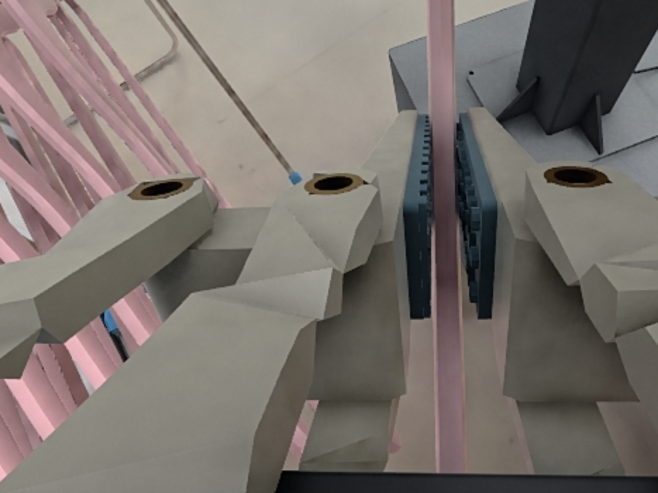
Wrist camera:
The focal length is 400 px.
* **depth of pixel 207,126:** 120.0 centimetres
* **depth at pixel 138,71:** 134.9 centimetres
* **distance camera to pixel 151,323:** 16.8 centimetres
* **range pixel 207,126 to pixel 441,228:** 121.5 centimetres
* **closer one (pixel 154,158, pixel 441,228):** Pixel 441,228
